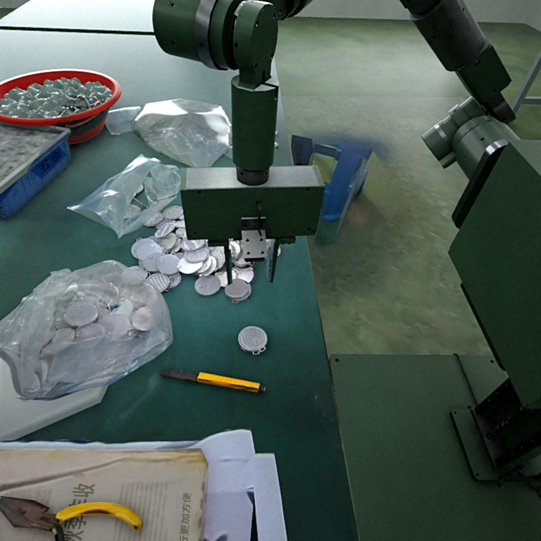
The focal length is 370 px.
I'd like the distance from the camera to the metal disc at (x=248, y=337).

around 53.7 cm

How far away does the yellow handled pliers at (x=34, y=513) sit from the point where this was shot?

around 30.3 cm

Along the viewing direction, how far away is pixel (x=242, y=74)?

around 32.0 cm

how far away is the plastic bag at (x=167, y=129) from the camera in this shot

around 87.1 cm

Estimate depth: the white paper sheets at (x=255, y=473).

around 33.1 cm

